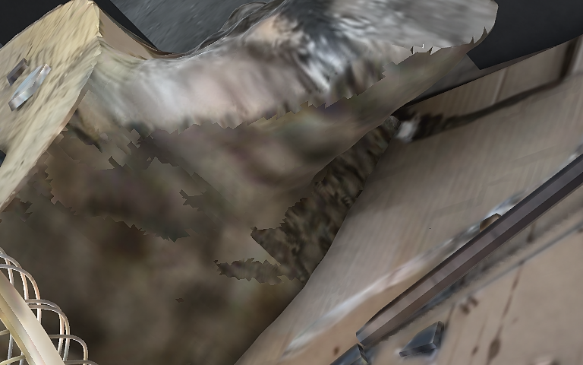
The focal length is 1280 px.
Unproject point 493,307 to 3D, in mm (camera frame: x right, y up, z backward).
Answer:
(127, -78, -801)

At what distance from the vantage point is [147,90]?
895 mm

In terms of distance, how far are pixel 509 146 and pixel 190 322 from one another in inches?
10.56

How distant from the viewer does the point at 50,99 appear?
0.924 m

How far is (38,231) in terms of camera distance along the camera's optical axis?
2.829 ft

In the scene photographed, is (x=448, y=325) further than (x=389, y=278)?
No

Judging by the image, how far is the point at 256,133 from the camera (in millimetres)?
897

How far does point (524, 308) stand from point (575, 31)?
0.293m

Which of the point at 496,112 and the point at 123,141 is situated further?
the point at 496,112

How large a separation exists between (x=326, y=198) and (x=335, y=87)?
172 mm

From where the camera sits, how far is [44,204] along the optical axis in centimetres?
86.1

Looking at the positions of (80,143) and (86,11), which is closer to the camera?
(80,143)

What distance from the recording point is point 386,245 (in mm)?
947

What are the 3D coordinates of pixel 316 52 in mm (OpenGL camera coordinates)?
(17, 88, -861)

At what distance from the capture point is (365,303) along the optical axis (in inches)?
35.81

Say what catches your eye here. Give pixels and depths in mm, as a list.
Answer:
- long dark bar (439, 282): 833 mm
- fan grille (41, 345): 561 mm
- dark triangular fragment (433, 332): 818 mm

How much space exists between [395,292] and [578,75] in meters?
0.207

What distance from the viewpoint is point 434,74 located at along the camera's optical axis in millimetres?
867
